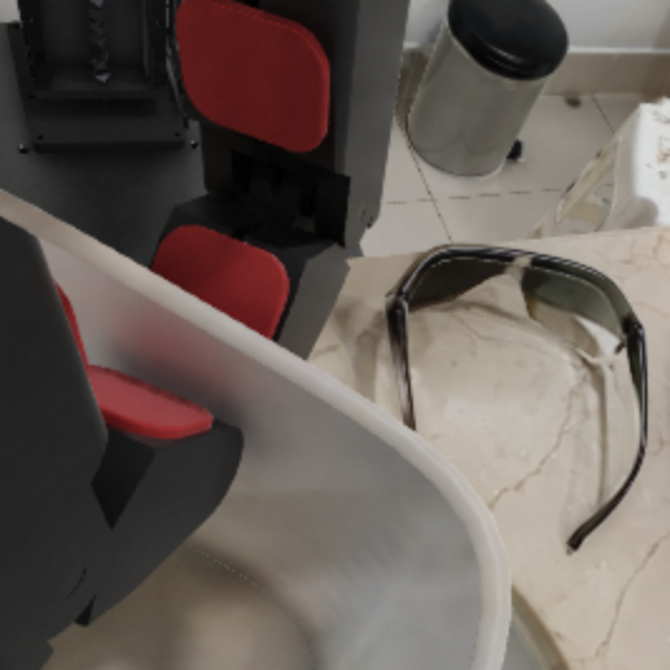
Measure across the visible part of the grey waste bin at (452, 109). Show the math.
True size: about 22.8 cm
Edges: (431, 59), (536, 100)
Apparent size = sqrt((536 - 431)^2 + (100 - 59)^2) = 113 px
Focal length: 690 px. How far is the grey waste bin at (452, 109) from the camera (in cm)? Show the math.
Distance = focal length * true size / apparent size = 690 * 22.8 / 113 = 139.2 cm
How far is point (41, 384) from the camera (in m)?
0.09
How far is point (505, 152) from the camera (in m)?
1.52
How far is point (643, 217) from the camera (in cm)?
104.0
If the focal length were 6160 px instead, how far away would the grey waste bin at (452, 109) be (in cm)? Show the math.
Distance = focal length * true size / apparent size = 6160 * 22.8 / 113 = 1242.9 cm
